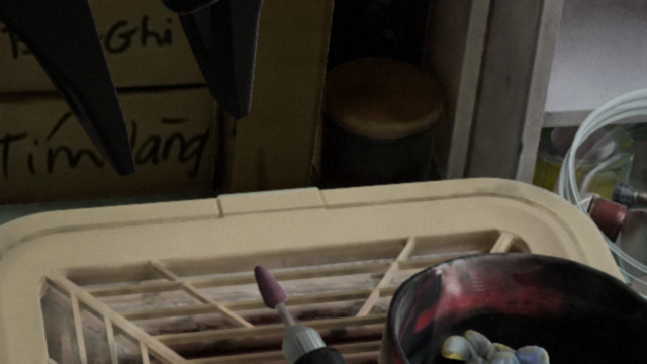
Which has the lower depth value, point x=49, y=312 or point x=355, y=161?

point x=49, y=312

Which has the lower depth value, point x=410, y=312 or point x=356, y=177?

point x=410, y=312

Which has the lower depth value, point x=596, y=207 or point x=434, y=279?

point x=434, y=279

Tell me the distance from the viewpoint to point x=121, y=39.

about 66.7 centimetres

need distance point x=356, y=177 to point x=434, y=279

about 19.2 centimetres

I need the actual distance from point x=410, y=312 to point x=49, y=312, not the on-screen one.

about 11.8 centimetres

